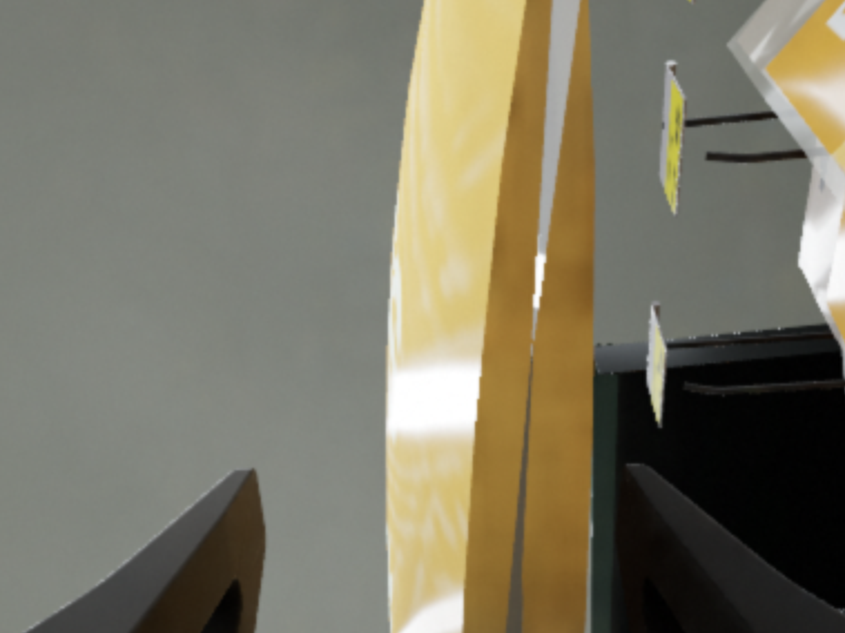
**which way to nudge the arm for the point at (x=830, y=299), left or right**
right

**Distance from the jaw tips to the point at (x=830, y=299) along the approach axis? Measure in centimetres. Number only.**
34.0

